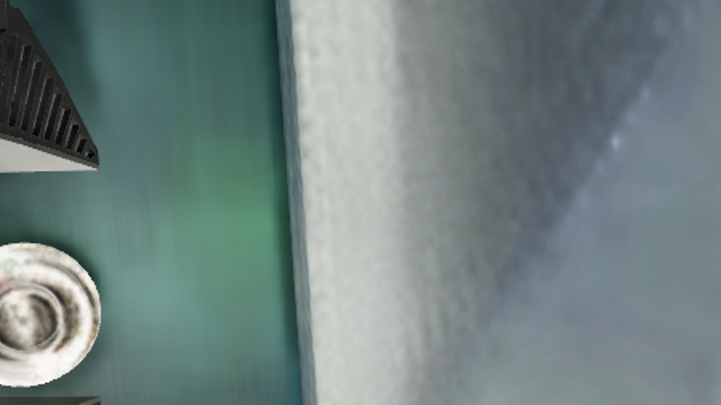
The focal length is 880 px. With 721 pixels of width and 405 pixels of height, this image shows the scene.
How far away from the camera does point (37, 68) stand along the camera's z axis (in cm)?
17.7

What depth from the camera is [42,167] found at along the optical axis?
0.650 feet

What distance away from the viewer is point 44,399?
0.197 metres

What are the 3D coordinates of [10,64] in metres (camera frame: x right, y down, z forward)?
(-0.065, -0.025, 0.166)

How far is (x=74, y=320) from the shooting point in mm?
221

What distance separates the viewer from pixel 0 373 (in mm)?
215

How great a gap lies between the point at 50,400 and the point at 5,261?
0.040 m

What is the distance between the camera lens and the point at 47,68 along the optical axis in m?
0.180

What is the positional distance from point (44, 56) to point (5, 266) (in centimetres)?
6.2

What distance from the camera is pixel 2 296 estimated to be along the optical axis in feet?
0.702

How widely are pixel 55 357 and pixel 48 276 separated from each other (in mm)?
21

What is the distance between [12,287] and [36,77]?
6.3 cm

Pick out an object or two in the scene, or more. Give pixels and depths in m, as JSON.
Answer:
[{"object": "round metal disc", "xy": [52, 301], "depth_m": 0.218}]

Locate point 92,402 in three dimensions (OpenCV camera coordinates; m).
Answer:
(-0.060, 0.044, 0.195)

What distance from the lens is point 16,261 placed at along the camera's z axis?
216mm
